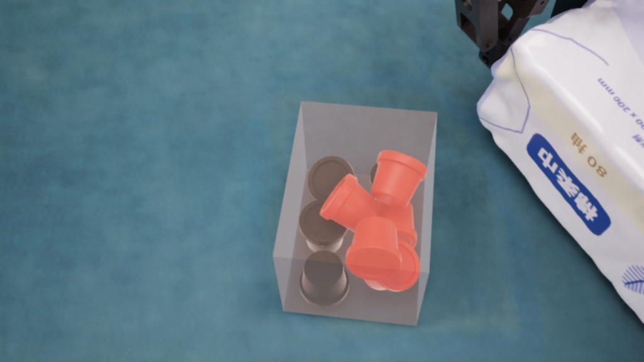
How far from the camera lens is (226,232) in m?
0.470

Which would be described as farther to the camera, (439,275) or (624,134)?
(439,275)

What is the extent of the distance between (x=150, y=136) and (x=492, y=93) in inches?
9.73

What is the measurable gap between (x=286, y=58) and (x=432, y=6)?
0.132 m

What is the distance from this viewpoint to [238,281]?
451 millimetres

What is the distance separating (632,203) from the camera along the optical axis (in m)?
0.376

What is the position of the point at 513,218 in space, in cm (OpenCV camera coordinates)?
(13.0, 2.5, 47.2)

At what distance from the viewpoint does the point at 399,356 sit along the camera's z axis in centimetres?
42.4

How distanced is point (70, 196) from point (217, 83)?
0.454ft

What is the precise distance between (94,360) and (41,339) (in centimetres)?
3.8

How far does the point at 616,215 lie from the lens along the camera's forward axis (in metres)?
0.394

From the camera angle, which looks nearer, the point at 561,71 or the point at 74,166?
the point at 561,71

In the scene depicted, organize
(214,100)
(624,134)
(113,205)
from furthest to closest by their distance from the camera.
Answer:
(214,100)
(113,205)
(624,134)

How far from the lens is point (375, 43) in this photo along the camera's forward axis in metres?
0.556

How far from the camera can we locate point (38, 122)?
52.1cm

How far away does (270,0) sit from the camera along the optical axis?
583mm

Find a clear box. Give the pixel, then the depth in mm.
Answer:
[366, 256], 372 mm

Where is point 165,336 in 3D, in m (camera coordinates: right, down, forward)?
(-0.098, 0.097, 0.433)
